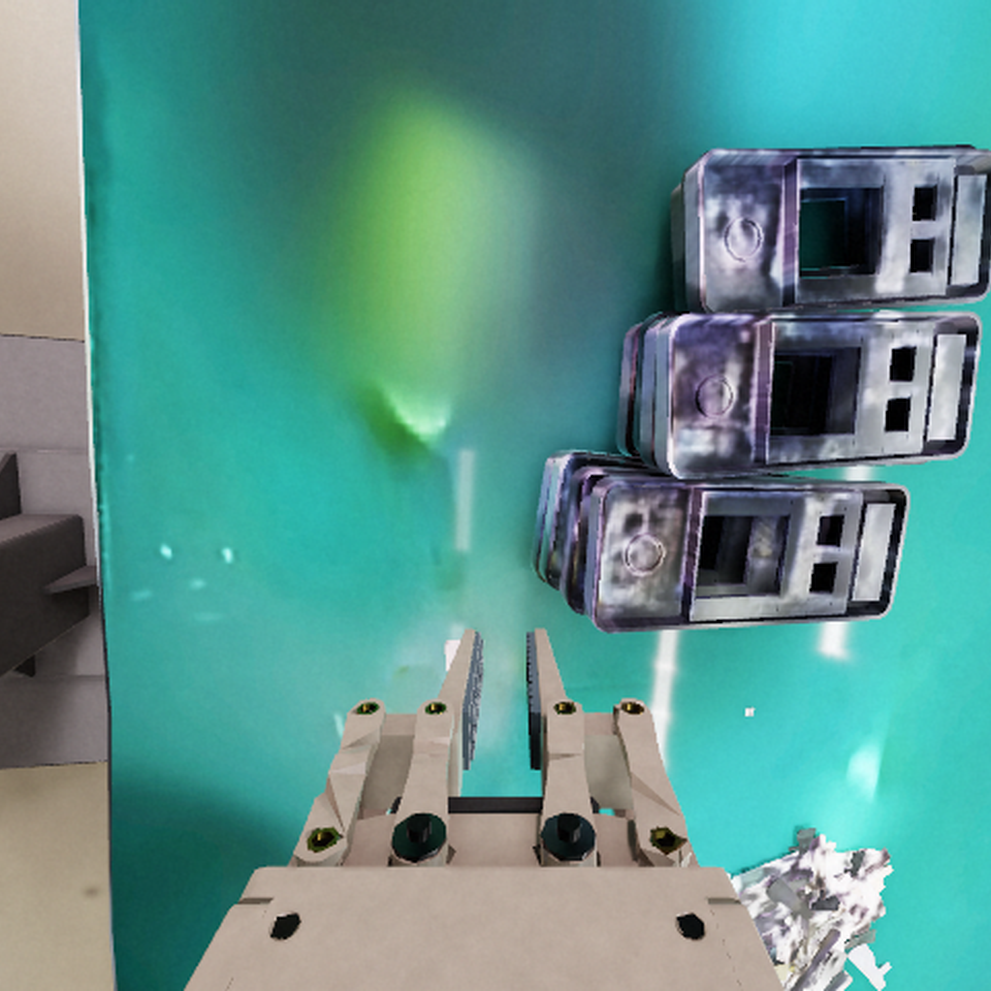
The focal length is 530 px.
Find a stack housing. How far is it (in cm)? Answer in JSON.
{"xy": [725, 372], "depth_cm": 19.0}
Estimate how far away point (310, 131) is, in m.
0.188
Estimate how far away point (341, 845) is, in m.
0.099
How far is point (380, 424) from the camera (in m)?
0.210
